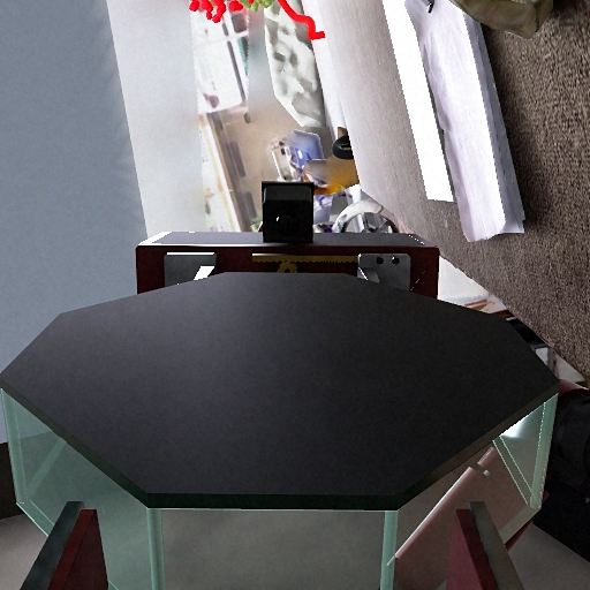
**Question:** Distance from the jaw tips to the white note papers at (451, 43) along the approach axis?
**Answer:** 39.4 cm forward.

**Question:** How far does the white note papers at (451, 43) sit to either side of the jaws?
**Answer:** My estimate is 11.7 cm right.

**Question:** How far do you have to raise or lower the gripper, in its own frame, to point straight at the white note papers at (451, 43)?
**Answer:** Move 8.4 cm up.

